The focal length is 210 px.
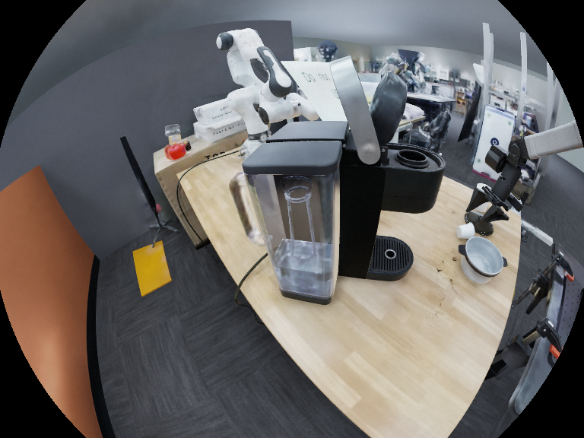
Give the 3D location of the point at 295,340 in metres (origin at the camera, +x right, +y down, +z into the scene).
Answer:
(0.007, 0.234, 0.353)

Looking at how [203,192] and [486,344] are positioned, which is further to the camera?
[203,192]

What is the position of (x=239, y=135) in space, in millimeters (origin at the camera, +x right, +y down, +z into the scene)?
(-402, -633, 1453)

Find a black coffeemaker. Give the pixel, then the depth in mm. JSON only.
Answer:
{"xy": [363, 195], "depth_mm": 307}

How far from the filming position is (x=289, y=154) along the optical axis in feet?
0.811

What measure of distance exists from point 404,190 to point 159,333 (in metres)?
1.520

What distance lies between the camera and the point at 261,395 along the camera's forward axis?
2.445 ft

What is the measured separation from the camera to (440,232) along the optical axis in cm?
50.2

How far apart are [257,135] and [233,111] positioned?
0.570 m

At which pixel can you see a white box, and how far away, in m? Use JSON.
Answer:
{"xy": [228, 128], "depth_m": 1.352}

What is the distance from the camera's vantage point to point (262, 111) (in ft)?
2.463

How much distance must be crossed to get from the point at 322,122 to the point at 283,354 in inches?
41.59

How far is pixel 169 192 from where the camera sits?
1218 millimetres

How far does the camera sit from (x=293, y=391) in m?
0.755

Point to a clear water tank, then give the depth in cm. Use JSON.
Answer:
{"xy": [296, 262], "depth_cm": 33.7}

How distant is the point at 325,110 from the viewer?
0.474m

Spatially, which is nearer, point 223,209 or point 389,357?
point 389,357

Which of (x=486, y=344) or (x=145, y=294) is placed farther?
(x=145, y=294)

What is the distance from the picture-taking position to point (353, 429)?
1.821 feet

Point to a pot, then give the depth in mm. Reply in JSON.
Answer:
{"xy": [475, 256], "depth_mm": 405}

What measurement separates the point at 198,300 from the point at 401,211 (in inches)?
53.31

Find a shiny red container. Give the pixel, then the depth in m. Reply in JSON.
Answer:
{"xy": [174, 150], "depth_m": 1.160}

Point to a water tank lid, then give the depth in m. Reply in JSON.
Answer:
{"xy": [299, 159], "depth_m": 0.233}
